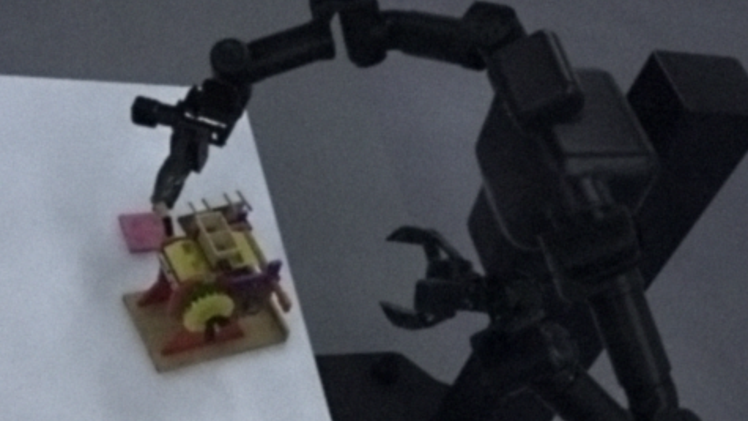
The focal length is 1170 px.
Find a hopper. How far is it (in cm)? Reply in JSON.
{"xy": [211, 243], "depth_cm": 189.9}
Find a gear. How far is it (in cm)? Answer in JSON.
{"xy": [200, 317], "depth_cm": 190.3}
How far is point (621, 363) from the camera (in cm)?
175.6
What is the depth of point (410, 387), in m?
2.777
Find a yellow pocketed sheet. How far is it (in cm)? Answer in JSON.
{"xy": [181, 253], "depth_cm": 193.4}
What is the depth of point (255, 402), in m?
2.025
